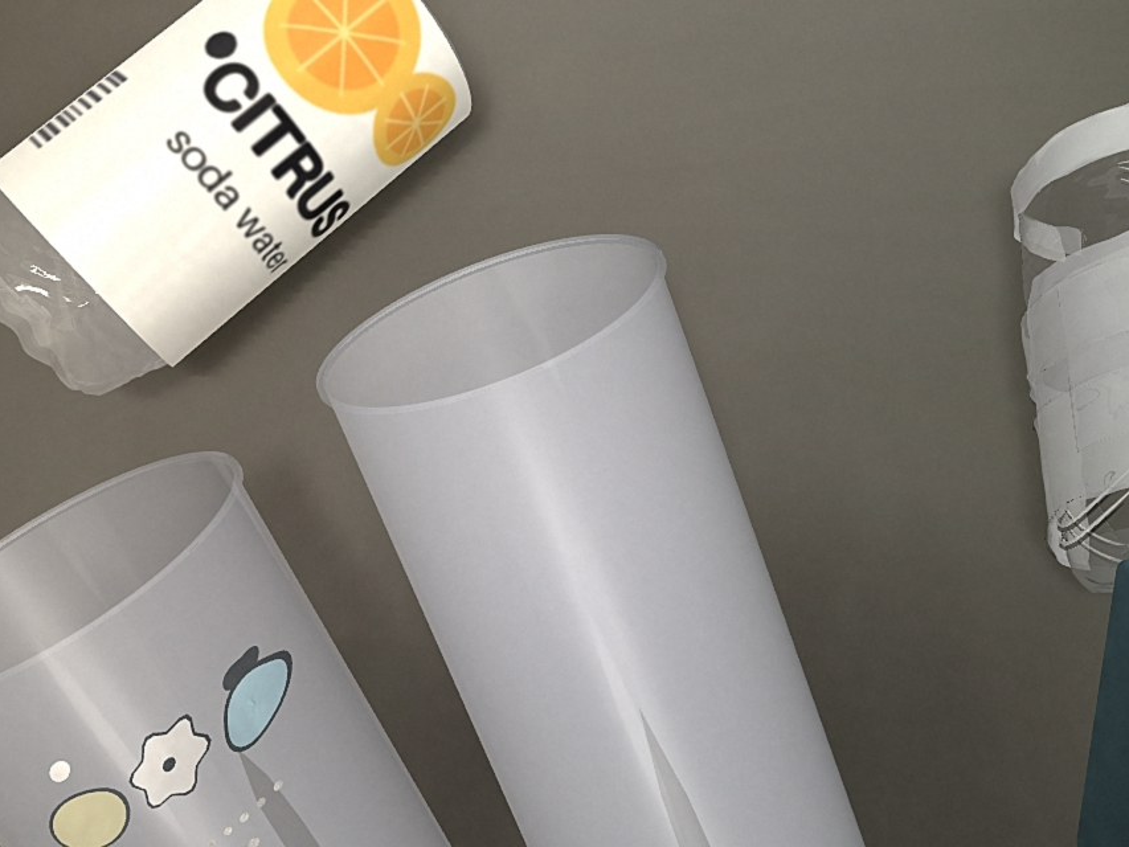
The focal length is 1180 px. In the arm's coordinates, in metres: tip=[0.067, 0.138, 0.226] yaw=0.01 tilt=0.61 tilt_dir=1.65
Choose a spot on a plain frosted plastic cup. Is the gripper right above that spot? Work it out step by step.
Plain frosted plastic cup: at (650, 593)
Spot straight below the gripper: (580, 764)
Error right in the picture ≈ 0.013 m
Error up in the picture ≈ 0.030 m
Picture right, in the arm's axes = (cos(yaw), sin(yaw)) = (cos(0.01), sin(0.01)) = (1.000, 0.010)
Picture up, in the arm's axes = (-sin(yaw), cos(yaw)) = (-0.010, 1.000)
Move = error right × picture right + error up × picture up = 0.013 × (1.000, 0.010) + 0.030 × (-0.010, 1.000) = (0.013, 0.030) m
Target = tip + move = (0.067, 0.138) + (0.013, 0.030) = (0.080, 0.168) m
Distance to move = √(0.013² + 0.030²) = 0.033 m
Lined up (within 0.02 m)? 0.033 ≥ 0.02, so no
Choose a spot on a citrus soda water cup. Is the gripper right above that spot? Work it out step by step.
Citrus soda water cup: at (82, 221)
Spot straight below the gripper: (580, 764)
Error right in the picture ≈ -0.107 m
Error up in the picture ≈ 0.112 m
Picture right, in the arm's axes = (cos(yaw), sin(yaw)) = (cos(0.01), sin(0.01)) = (1.000, 0.010)
Picture up, in the arm's axes = (-sin(yaw), cos(yaw)) = (-0.010, 1.000)
Move = error right × picture right + error up × picture up = -0.107 × (1.000, 0.010) + 0.112 × (-0.010, 1.000) = (-0.108, 0.111) m
Target = tip + move = (0.067, 0.138) + (-0.108, 0.111) = (-0.041, 0.249) m
Distance to move = √((-0.108)² + 0.111²) = 0.155 m
Lined up (within 0.02 m)? 0.155 ≥ 0.02, so no
